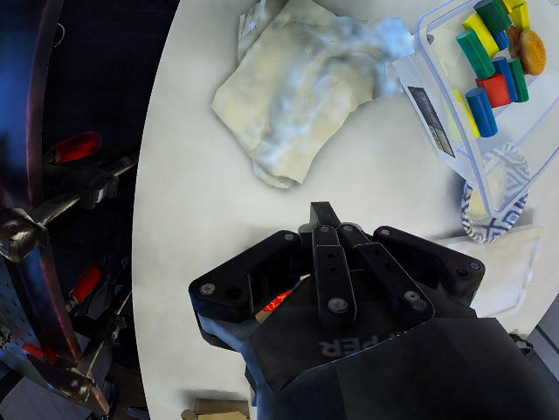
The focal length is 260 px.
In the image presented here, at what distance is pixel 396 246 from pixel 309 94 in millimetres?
168

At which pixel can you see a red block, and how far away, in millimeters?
[493, 82], 221 millimeters

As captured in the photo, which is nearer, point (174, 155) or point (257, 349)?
point (257, 349)

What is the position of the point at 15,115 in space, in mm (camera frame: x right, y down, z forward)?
(-178, -63, 105)

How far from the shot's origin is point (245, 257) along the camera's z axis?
0.11 m

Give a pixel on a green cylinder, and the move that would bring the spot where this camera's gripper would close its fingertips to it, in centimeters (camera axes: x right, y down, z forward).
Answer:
[474,51], offset (20.3, -18.9, 3.6)

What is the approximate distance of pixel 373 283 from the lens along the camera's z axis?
0.09 metres

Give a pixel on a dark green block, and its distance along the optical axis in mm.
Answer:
[492,18], 186 mm

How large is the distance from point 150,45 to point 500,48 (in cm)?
109.1

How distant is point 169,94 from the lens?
247 millimetres

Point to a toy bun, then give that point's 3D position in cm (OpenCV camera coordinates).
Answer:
[532,61], at (35.6, -20.9, 20.5)

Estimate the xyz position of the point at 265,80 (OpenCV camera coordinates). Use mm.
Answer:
(-14, -126, 237)

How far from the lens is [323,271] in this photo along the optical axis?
9.0 cm

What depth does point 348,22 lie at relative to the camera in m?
0.19

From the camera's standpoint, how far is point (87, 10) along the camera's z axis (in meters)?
0.70

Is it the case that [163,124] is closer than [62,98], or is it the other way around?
[163,124]

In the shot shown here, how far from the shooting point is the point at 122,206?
107.2 cm

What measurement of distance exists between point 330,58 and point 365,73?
0.04m

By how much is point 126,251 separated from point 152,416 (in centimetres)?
83.9

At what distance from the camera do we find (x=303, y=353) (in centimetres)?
6.5

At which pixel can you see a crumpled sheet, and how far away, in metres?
(279, 109), 0.247 metres

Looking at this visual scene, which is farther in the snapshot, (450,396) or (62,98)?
(62,98)

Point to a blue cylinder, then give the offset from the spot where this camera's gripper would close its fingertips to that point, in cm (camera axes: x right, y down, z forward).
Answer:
(476,96), offset (20.8, -13.8, 5.8)
